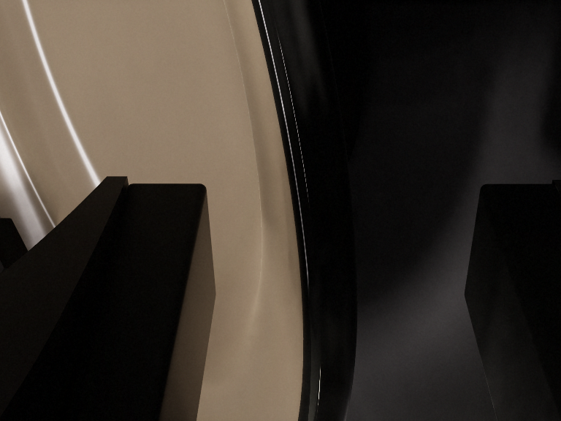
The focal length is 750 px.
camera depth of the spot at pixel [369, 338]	0.195 m
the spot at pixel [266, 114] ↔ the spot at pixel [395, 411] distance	0.124 m
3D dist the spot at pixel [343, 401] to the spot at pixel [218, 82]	0.072 m
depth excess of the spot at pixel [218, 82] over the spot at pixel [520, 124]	0.023 m
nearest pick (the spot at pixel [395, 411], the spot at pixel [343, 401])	the spot at pixel [343, 401]
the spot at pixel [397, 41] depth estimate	0.145 m
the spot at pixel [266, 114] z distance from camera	0.098 m
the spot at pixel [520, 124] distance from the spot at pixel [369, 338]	0.086 m
